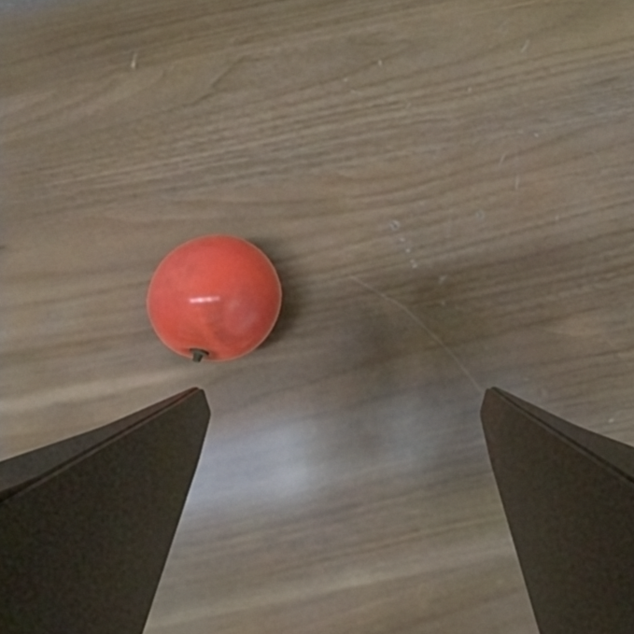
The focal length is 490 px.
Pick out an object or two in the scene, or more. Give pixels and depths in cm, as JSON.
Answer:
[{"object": "red apple", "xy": [213, 274], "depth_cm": 20.2}]

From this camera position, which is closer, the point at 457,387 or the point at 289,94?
the point at 457,387

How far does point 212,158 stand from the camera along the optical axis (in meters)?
0.268

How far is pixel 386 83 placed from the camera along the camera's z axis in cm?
26.3

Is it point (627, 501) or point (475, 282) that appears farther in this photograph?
point (475, 282)

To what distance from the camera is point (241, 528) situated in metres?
0.246

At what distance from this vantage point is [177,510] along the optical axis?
11.8 cm

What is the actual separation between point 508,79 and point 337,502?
24.0 cm

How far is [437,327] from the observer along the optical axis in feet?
0.806

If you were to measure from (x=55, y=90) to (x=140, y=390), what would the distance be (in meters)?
0.179

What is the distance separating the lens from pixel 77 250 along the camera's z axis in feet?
0.885

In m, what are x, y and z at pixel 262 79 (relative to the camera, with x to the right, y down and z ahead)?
(-0.030, -0.136, 0.270)

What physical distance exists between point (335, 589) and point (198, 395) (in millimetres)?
157

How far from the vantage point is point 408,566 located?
0.236 metres

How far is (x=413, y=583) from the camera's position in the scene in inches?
9.26

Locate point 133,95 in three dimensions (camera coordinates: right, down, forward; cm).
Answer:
(-10.4, -12.7, 27.7)

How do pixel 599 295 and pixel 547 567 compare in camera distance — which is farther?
pixel 599 295

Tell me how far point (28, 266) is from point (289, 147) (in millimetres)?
152
